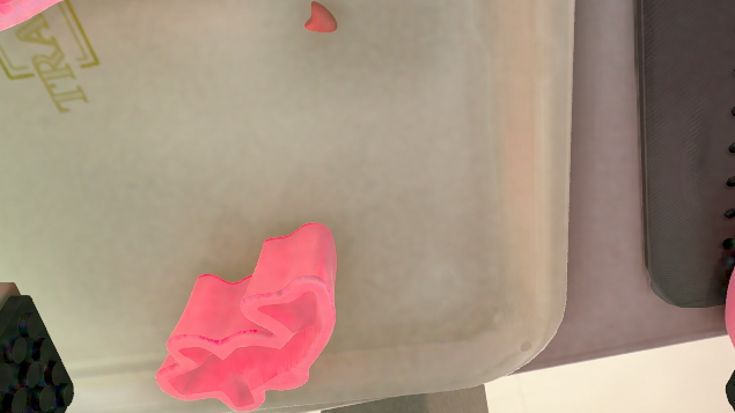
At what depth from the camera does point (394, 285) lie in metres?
0.22

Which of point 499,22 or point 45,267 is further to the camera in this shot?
point 45,267

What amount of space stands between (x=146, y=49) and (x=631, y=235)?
162mm

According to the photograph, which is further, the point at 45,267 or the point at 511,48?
the point at 45,267

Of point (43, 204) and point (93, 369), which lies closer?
point (43, 204)

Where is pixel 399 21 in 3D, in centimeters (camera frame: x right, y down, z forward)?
(0.8, -4.8, 16.2)

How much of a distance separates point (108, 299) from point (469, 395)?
515mm

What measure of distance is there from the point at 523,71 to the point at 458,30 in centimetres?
2.0

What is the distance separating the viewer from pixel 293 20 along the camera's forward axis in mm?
162

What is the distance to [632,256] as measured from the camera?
8.48 inches

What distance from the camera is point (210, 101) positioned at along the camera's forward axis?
0.18 m

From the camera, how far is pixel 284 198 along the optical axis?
19.8 cm

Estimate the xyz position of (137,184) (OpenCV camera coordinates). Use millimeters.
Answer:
(-71, -7, 195)

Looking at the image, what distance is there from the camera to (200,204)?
0.20 meters

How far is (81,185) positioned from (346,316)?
0.328 feet

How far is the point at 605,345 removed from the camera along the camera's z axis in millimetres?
244

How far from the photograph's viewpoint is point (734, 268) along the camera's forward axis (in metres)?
0.21
